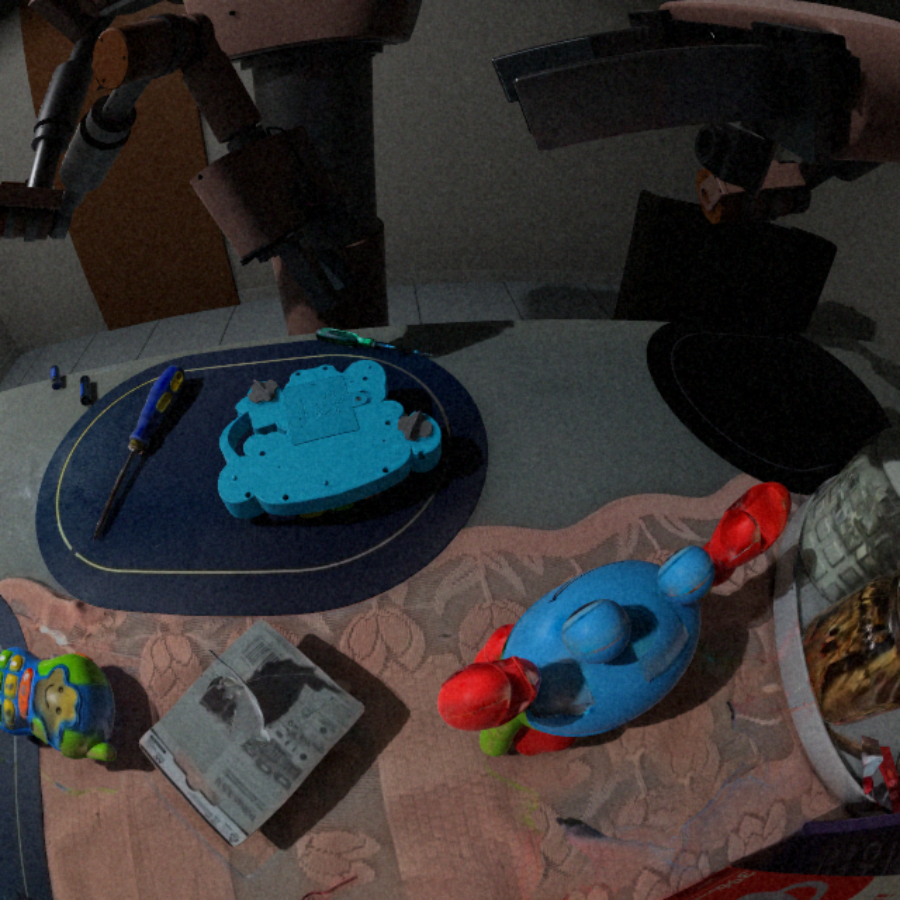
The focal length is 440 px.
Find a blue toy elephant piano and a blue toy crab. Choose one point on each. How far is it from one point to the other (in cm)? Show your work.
Blue toy elephant piano: pixel (353, 454), depth ≈ 31.0 cm
Blue toy crab: pixel (560, 668), depth ≈ 16.6 cm
Gap in the image plane ≈ 14.5 cm
Depth gap = 31.0 - 16.6 = 14.4 cm
Total distance = sqrt(gap in the image plane^2 + depth gap^2) = sqrt(14.5^2 + 14.4^2) = 20.4 cm
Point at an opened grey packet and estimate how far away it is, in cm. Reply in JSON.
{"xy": [265, 743], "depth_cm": 18.6}
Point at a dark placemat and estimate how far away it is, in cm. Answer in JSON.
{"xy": [726, 402], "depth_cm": 42.1}
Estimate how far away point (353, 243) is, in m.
0.552
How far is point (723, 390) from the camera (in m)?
0.435
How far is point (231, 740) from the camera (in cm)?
18.4
